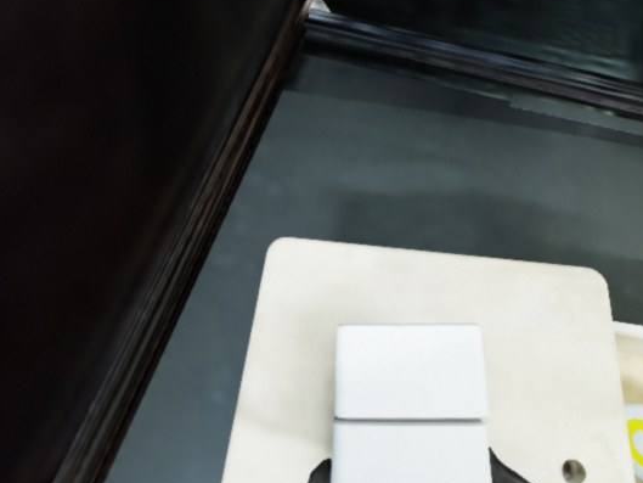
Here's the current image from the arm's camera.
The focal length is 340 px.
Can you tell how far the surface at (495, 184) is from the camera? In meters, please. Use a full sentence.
The distance from the camera to the surface at (495, 184) is 0.260 m.

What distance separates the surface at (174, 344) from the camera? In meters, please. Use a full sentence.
The range from the camera to the surface at (174, 344) is 0.266 m.

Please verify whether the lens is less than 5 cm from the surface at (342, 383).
No

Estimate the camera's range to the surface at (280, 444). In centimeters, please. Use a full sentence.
The depth of the surface at (280, 444) is 13.6 cm.

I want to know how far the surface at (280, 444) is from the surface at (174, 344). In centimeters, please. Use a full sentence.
Between the surface at (280, 444) and the surface at (174, 344), the distance is 15.7 cm.

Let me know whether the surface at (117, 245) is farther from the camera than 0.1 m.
Yes

